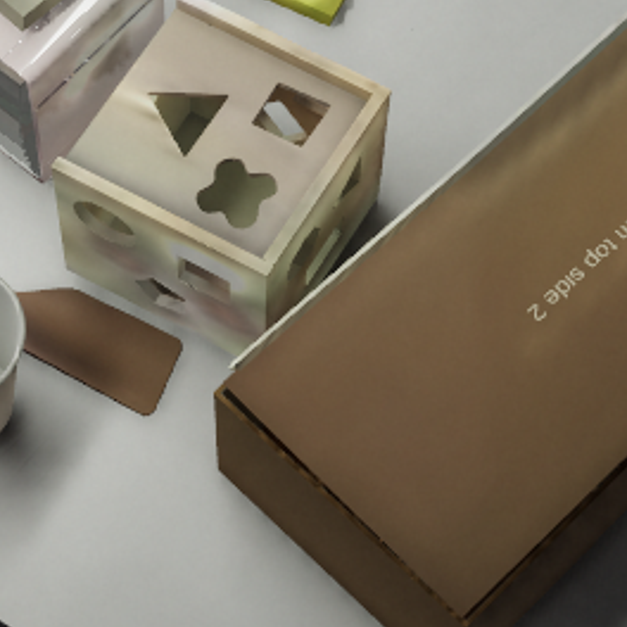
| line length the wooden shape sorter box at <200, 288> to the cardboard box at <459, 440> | 0.2 metres |
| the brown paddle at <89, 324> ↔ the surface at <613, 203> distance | 0.3 metres |
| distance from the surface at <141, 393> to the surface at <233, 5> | 0.3 metres |
